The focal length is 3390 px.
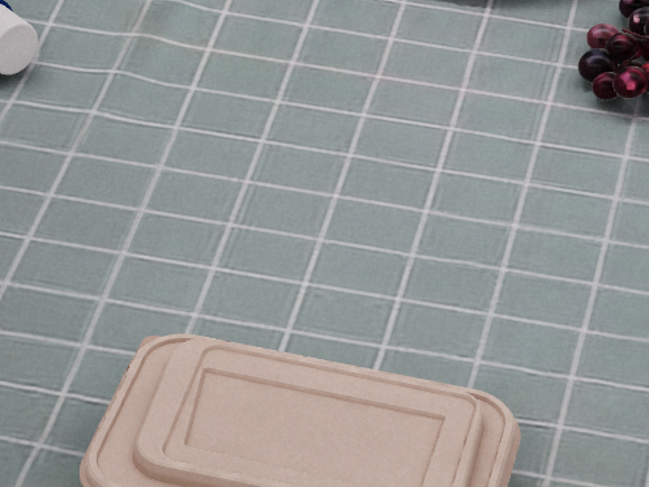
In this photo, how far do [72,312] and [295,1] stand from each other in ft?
1.02

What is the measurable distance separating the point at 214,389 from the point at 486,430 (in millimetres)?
127

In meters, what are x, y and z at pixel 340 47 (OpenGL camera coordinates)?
(0.009, 0.109, -1.884)

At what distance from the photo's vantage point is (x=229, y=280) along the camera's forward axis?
1.71m

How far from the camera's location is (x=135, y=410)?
1563mm

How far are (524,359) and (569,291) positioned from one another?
0.204 ft

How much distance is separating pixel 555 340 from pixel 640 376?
48mm

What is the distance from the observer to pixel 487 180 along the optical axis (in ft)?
5.87

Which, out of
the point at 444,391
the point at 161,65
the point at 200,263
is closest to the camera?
the point at 444,391

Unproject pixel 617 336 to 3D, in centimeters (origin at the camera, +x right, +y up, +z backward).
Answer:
(14.6, -4.6, -169.0)

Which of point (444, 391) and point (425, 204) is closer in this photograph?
point (444, 391)

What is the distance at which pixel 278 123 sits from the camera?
1.82 m

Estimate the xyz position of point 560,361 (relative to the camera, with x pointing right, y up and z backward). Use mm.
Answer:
(117, -58, -1671)

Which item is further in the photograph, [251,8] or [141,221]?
[251,8]

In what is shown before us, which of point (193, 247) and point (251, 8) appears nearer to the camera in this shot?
point (193, 247)

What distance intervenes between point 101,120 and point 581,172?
0.26 m

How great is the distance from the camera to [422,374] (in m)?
1.66

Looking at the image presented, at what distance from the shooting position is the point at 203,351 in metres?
1.59

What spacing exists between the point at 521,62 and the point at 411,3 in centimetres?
8.1

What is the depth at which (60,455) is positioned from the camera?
159.5 centimetres

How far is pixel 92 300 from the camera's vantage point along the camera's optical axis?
1.69 m

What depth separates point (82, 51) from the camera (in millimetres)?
1867

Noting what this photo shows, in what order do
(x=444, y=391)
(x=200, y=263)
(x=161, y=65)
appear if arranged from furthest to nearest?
(x=161, y=65) > (x=200, y=263) > (x=444, y=391)
